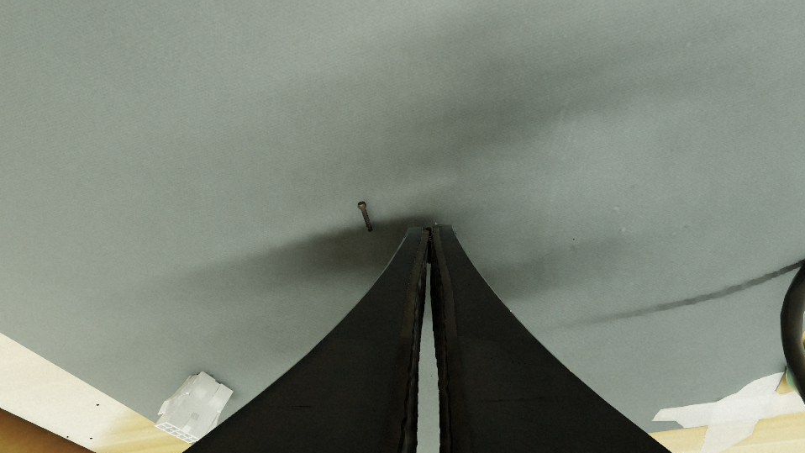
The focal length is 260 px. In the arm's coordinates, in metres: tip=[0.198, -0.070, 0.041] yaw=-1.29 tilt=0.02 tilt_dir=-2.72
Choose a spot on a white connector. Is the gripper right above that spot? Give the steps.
White connector: at (205, 402)
Going straight down, the gripper lands at: (430, 222)
Error right in the picture ≈ -0.131 m
Error up in the picture ≈ -0.116 m
Picture right, in the arm's axes = (cos(yaw), sin(yaw)) = (cos(-1.29), sin(-1.29)) = (0.277, -0.961)
Picture up, in the arm's axes = (-sin(yaw), cos(yaw)) = (0.961, 0.277)
Move = error right * picture right + error up * picture up = -0.131 * (0.277, -0.961) + (-0.116) * (0.961, 0.277) = (-0.148, 0.094) m
Target = tip + move = (0.198, -0.070) + (-0.148, 0.094) = (0.050, 0.024) m
Length of the move = sqrt((-0.148)^2 + 0.094^2) = 0.175 m
Lined up (within 0.02 m)? 0.175 >= 0.02, so no
